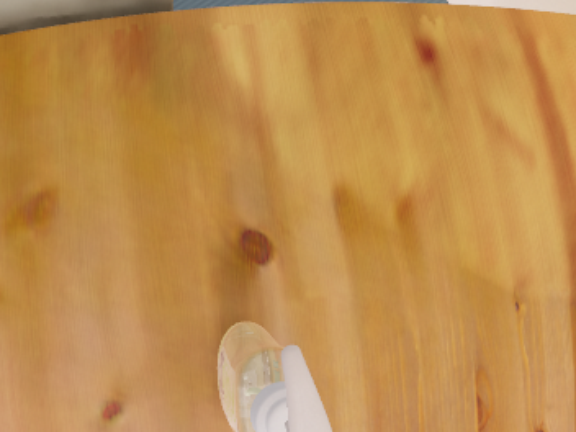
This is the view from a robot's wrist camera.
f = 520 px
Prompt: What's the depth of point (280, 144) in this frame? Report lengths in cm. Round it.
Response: 37 centimeters.

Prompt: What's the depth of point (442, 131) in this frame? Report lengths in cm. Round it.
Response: 40 centimeters.

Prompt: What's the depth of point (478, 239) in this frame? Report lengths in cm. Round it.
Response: 39 centimeters.

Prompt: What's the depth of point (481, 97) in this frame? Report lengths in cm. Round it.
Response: 42 centimeters.

